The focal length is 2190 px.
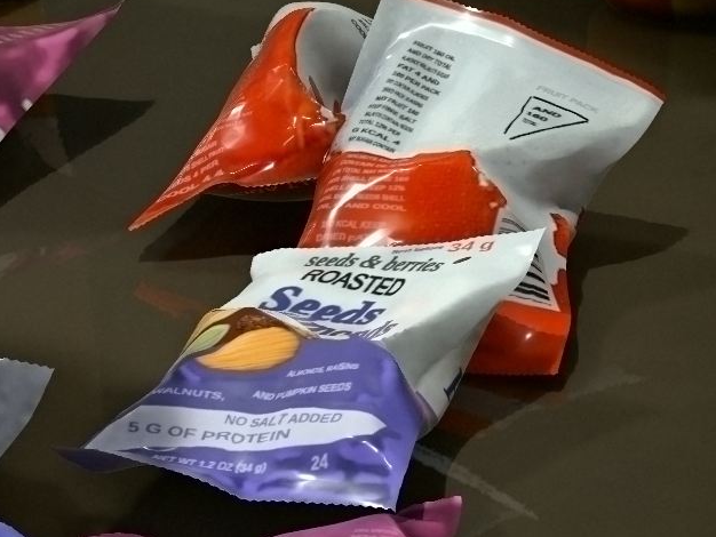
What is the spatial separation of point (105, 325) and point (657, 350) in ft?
0.43

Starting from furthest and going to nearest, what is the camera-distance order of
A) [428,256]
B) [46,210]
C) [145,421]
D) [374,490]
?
[46,210] → [428,256] → [145,421] → [374,490]

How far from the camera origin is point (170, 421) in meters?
0.44

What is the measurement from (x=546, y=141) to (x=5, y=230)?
0.15 m

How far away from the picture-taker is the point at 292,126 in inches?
21.67

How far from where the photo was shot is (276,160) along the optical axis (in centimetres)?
55.0

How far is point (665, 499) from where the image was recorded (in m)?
0.45

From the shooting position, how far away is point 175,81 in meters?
0.67

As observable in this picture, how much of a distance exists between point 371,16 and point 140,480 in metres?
0.28

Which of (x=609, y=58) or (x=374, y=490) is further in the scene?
(x=609, y=58)

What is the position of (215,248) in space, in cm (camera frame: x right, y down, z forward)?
(-3.7, -0.5, 56.2)

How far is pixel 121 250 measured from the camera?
1.844ft

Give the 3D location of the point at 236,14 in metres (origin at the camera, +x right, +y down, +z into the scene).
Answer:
(-0.040, -0.083, 0.718)

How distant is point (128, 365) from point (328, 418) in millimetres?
95

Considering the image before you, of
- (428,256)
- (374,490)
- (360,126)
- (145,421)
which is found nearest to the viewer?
(374,490)

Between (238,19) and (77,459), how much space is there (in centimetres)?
29.4

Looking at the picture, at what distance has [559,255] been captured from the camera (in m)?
0.52

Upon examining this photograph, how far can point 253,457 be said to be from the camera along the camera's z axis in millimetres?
429

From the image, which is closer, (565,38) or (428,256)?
(428,256)

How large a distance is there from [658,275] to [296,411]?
144 mm

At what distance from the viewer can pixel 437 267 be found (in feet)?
1.60

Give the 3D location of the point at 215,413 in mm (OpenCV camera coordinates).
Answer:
(-29, 29, 440)

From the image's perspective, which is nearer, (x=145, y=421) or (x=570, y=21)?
(x=145, y=421)
